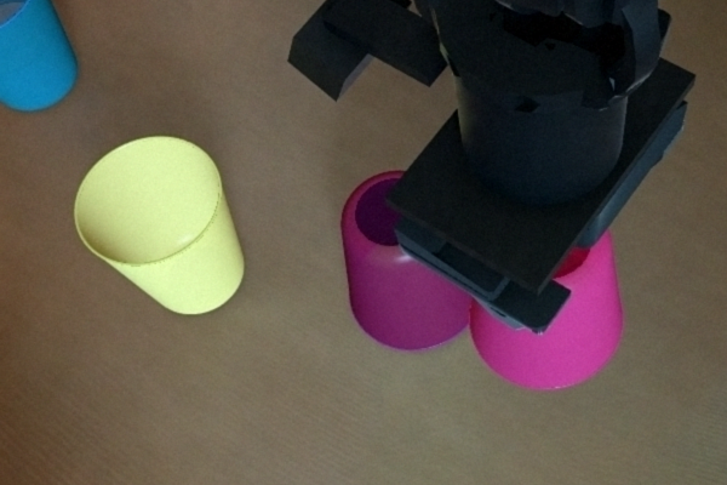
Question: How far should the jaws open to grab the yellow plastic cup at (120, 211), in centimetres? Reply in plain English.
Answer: 9.7 cm, roughly.

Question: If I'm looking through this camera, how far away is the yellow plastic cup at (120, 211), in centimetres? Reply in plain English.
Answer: Roughly 55.9 cm from the viewpoint.

